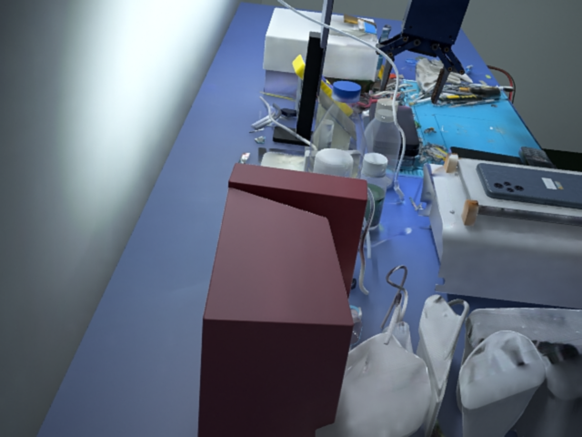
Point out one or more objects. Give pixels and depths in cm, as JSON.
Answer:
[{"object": "smartphone", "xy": [503, 176], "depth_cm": 75.6}]

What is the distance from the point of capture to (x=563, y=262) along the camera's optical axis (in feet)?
2.313

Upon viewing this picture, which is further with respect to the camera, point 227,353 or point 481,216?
point 481,216

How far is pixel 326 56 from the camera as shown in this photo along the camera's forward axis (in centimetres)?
118.7

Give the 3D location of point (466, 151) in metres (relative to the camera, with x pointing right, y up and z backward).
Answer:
(0.283, 0.108, -1.056)

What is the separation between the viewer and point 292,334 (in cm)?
45.5

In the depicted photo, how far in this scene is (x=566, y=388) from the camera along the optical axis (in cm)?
57.3

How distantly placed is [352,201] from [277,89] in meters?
0.688

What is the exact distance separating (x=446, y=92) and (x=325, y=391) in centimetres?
95.2

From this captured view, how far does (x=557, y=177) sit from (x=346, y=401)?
414 mm

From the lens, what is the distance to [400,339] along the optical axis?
0.609 meters

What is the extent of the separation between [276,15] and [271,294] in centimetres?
94.6

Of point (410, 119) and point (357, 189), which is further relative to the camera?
point (410, 119)

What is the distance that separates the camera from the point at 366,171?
2.686ft

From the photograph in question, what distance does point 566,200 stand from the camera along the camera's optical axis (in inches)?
28.37

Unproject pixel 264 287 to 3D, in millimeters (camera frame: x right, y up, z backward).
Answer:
(-20, -51, -481)

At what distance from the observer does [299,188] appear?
0.602 meters

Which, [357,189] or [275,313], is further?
[357,189]
